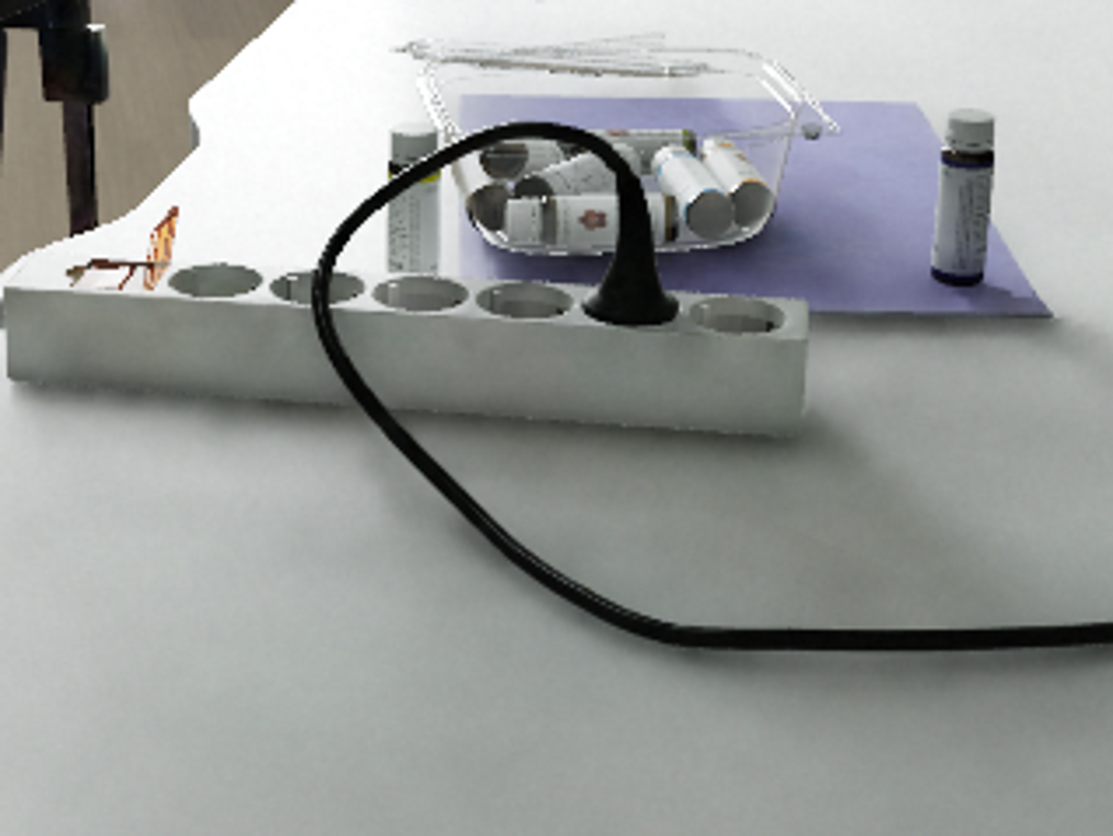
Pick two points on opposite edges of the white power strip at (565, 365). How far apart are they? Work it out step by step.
Physical size ≈ 5.7 cm
Endpoints: (562, 419), (571, 283)
Apparent size = √((571 − 562)² + (419 − 283)²) = 136 px
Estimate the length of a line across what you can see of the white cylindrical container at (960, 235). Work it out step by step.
Physical size ≈ 6.4 cm
Endpoints: (956, 286), (968, 150)
Apparent size = √((968 − 956)² + (286 − 150)²) = 137 px
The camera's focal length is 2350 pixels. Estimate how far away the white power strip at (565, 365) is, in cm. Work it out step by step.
Distance = focal length × physical size ÷ apparent size = 2350 × 5.7 ÷ 136 = 98.5 cm
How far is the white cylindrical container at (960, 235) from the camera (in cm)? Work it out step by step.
Distance = focal length × physical size ÷ apparent size = 2350 × 6.4 ÷ 137 = 109.8 cm
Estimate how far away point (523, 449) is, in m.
0.899
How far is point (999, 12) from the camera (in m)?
1.532
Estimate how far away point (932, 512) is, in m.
0.852
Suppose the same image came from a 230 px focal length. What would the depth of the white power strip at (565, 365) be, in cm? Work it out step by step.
Distance = focal length × physical size ÷ apparent size = 230 × 5.7 ÷ 136 = 9.6 cm
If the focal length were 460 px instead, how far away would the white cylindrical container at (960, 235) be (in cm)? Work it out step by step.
Distance = focal length × physical size ÷ apparent size = 460 × 6.4 ÷ 137 = 21.5 cm
